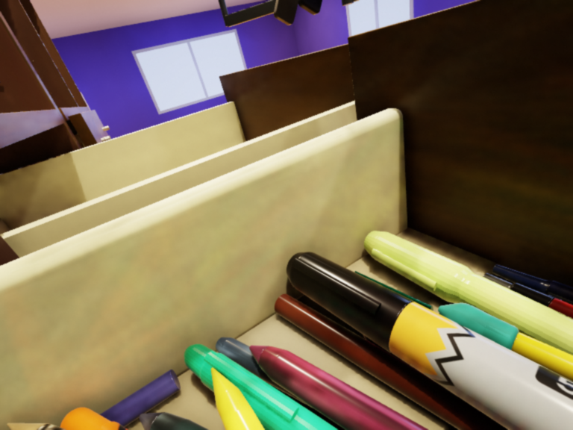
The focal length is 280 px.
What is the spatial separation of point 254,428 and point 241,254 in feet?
0.215

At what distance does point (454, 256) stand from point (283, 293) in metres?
0.092

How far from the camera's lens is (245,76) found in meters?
0.376

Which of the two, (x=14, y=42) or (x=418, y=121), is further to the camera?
(x=14, y=42)

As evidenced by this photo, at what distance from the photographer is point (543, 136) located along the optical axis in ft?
0.336

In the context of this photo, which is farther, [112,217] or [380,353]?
[112,217]

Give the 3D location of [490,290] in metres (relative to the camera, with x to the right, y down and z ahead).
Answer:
(0.078, 0.029, 0.109)

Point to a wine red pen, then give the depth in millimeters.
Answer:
[333,396], 86 millimeters

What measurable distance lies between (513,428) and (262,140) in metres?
0.161

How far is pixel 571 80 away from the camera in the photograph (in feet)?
0.296

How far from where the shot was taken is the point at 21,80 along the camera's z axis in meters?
0.340

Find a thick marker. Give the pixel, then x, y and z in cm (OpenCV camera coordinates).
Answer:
(468, 361), at (5.0, 4.0, 7.8)

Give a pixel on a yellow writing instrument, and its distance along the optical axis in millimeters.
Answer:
[245, 416], 71 millimeters

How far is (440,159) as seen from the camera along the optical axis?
141mm

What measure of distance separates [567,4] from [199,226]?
137mm

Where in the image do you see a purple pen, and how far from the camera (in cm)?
(124, 413), 10.9 cm

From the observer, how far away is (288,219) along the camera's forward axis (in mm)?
130

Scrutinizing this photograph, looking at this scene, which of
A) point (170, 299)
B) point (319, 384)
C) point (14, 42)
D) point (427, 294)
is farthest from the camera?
point (14, 42)

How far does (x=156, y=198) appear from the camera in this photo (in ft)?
0.510

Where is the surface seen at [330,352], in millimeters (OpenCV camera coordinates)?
(18, 58, 120)

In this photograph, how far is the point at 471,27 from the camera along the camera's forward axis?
106 millimetres
